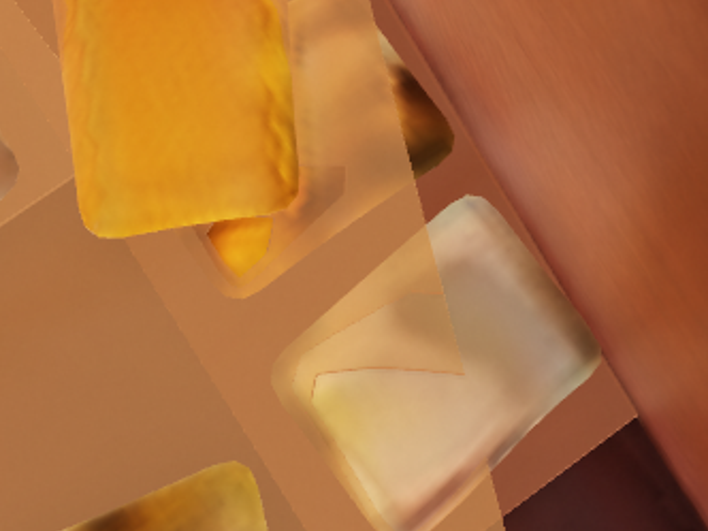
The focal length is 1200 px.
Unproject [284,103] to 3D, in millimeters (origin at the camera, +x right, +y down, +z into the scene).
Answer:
(-9, -22, 163)

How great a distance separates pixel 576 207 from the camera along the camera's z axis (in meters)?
0.140

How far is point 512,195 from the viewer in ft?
0.533

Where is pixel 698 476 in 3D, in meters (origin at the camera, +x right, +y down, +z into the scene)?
(0.042, 0.026, 0.143)

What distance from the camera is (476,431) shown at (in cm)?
15.1

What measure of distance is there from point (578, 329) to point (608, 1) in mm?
58

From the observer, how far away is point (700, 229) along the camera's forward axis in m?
0.111

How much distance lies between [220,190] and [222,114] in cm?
1.1

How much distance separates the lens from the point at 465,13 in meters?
0.147

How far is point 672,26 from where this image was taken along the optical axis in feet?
0.324

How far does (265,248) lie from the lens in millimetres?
159

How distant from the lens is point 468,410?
0.497 ft
